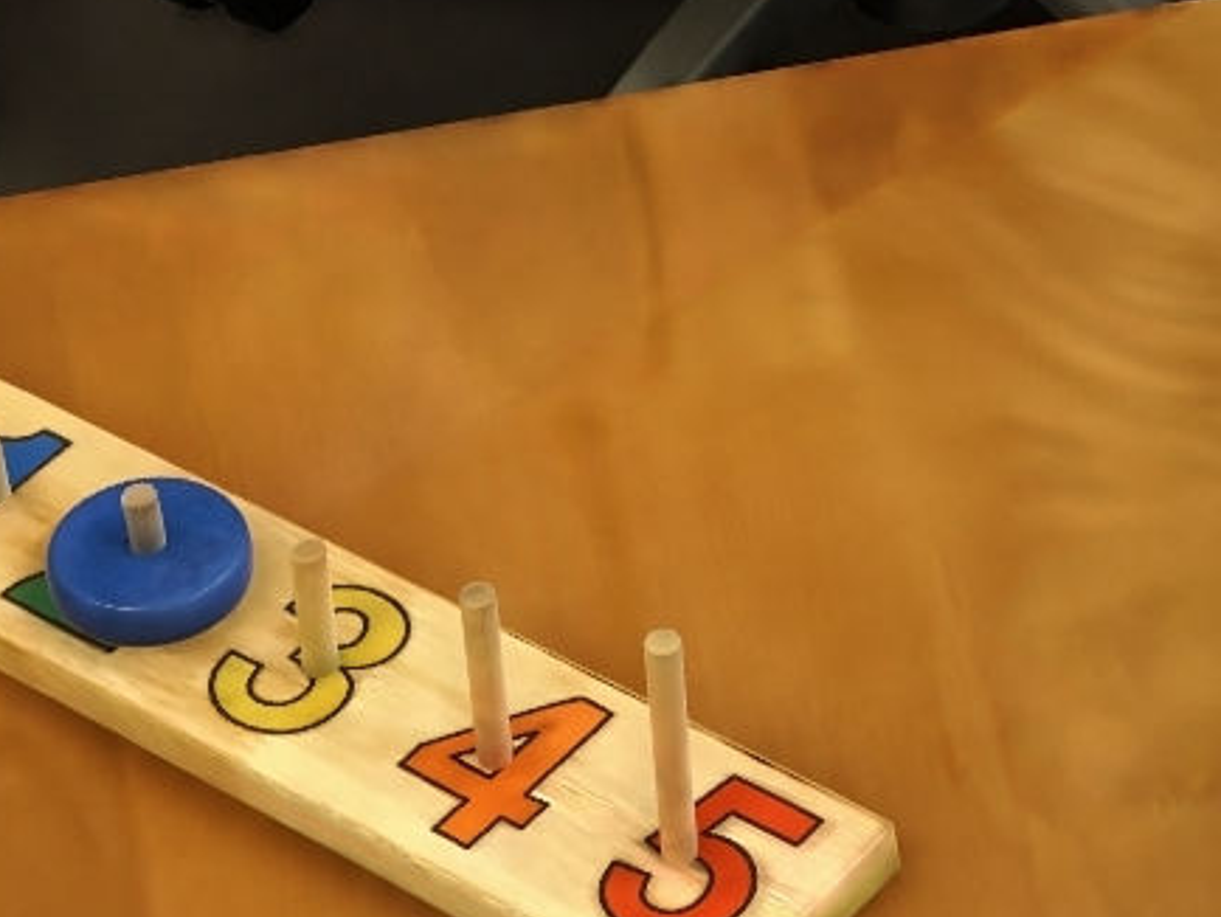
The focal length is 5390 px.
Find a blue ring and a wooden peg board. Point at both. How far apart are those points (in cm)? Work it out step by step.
Blue ring: at (125, 597), depth ≈ 98.0 cm
Wooden peg board: at (265, 707), depth ≈ 96.9 cm
Gap in the image plane ≈ 3.2 cm
Depth gap = 98.0 - 96.9 = 1.1 cm
Total distance = √(gap in the image plane² + depth gap²) = √(3.2² + 1.1²) = 3.4 cm
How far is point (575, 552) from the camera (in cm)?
100.6
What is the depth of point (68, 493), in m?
1.018
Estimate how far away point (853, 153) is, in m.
1.081
